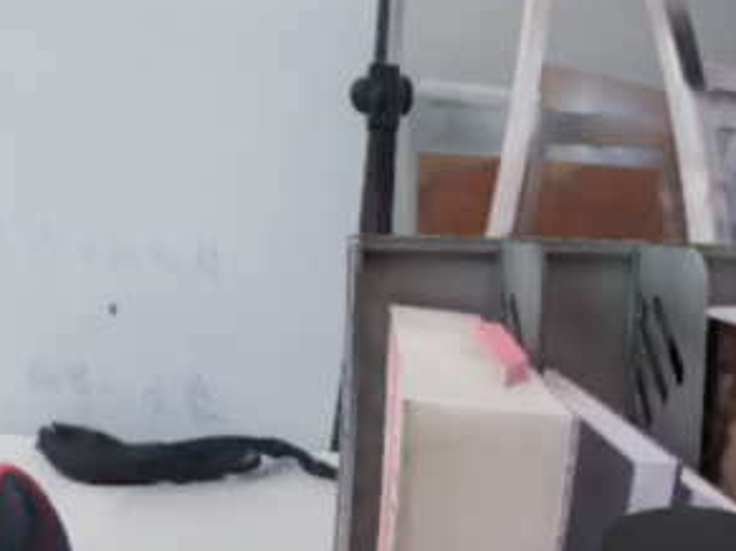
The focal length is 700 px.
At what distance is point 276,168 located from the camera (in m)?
0.937

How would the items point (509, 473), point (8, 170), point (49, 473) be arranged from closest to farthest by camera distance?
point (509, 473) < point (49, 473) < point (8, 170)

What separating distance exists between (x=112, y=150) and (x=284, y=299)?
12.34 inches

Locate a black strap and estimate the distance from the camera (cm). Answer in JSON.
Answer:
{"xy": [104, 453], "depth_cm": 78.7}

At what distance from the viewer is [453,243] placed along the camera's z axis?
13.49 inches

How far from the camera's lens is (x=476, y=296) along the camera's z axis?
0.349 meters

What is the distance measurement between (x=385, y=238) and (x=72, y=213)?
2.267 ft

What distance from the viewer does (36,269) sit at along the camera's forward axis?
0.890 meters

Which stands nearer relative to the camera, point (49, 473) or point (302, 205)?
point (49, 473)

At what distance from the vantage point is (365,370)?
35.0 cm

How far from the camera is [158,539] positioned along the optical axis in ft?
2.071

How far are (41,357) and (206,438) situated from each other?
277 mm

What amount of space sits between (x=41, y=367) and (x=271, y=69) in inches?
20.88

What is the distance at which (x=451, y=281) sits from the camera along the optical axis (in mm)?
348

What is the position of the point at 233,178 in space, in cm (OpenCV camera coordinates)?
(-18.0, -13.2, 92.8)

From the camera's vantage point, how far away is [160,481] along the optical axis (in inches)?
30.17

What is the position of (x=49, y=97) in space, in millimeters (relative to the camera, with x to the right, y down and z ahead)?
(-435, -249, 874)
